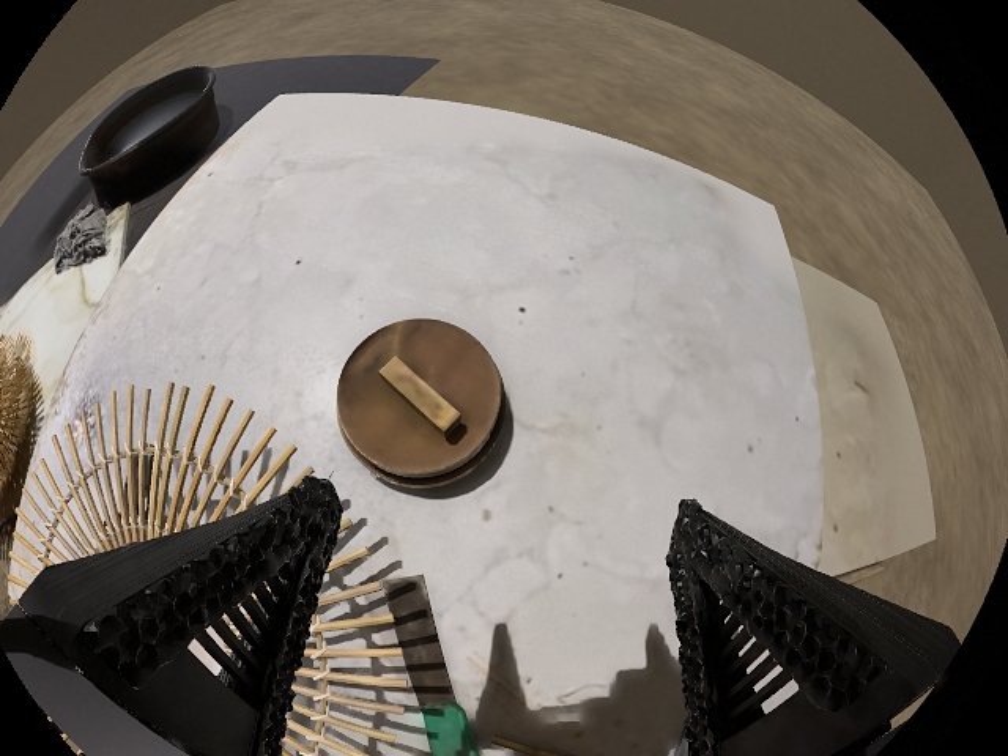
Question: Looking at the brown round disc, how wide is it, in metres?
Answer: 0.110

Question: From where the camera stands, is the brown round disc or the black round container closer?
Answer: brown round disc

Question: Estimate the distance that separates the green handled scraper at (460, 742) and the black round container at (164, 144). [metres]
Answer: 1.083

